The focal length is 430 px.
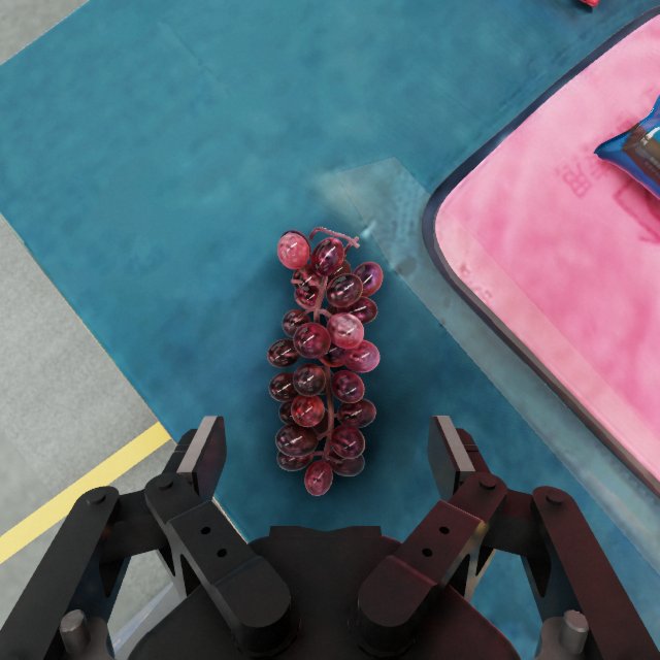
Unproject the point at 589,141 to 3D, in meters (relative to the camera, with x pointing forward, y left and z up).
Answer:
(0.289, -0.175, 0.127)

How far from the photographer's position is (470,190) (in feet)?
0.93

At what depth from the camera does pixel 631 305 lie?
271 mm

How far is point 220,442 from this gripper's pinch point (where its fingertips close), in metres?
0.04

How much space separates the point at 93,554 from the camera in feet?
0.36

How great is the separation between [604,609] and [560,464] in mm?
187

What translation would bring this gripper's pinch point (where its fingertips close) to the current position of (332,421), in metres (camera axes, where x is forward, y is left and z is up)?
(0.055, -0.003, -0.009)

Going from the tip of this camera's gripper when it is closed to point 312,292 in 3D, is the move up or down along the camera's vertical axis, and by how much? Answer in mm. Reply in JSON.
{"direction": "up", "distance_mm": 63}

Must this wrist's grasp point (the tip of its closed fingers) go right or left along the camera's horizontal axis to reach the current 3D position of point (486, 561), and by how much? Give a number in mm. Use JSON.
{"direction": "right", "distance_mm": 49}

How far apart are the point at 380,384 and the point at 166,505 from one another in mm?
167

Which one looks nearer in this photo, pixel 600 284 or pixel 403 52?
pixel 600 284

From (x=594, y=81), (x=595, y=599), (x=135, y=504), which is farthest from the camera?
(x=594, y=81)

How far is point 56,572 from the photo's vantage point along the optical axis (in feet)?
0.34

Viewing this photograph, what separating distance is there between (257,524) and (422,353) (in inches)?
5.75

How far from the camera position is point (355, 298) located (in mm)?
234

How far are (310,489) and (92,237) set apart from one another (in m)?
0.22

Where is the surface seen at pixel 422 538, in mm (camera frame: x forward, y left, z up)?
(108, -23, -53)

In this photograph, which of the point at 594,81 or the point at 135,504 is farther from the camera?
the point at 594,81

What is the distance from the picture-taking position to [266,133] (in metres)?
0.30

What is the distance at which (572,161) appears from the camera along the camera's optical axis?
11.28 inches

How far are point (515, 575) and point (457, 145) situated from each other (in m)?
0.28

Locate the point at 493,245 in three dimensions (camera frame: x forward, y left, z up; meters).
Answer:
(0.277, -0.105, 0.054)

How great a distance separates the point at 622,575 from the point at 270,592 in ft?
0.86

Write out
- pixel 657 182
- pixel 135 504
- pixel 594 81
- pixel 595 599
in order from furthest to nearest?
pixel 594 81
pixel 657 182
pixel 135 504
pixel 595 599

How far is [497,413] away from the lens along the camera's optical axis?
269mm

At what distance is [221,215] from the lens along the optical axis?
290mm
